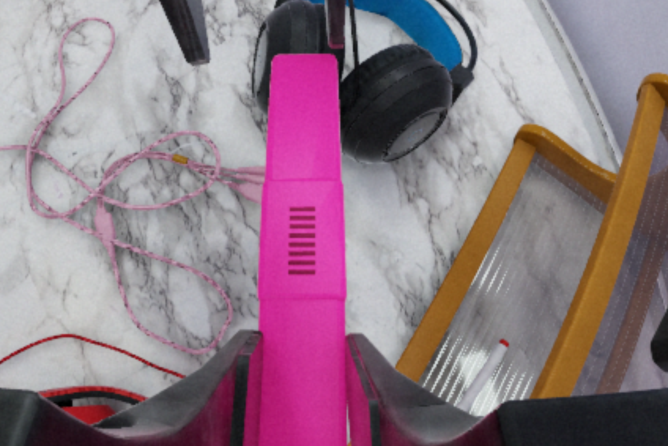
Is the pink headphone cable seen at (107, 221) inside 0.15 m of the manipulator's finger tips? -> no
